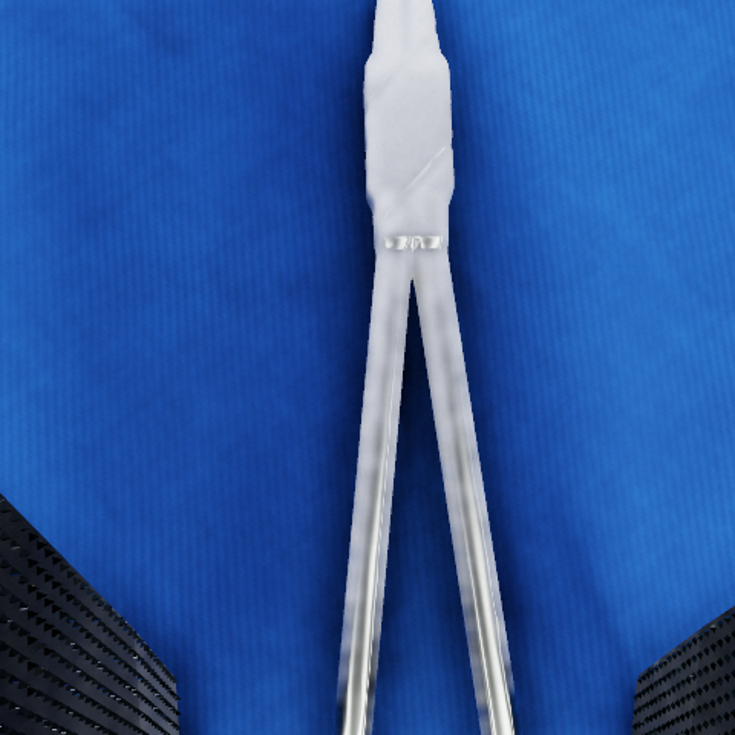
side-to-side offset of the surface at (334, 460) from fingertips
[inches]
left 0.3
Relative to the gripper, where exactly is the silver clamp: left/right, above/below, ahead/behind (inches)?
right 0.0 / up 2.0 / forward 1.0
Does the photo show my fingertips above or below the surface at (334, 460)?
below
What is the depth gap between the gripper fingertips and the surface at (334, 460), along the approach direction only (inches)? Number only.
0.6
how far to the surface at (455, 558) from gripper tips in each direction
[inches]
right 0.2 / up 0.3 / forward 0.3
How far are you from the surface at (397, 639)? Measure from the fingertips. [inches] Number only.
0.3
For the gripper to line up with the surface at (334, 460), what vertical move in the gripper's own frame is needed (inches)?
up 0.6
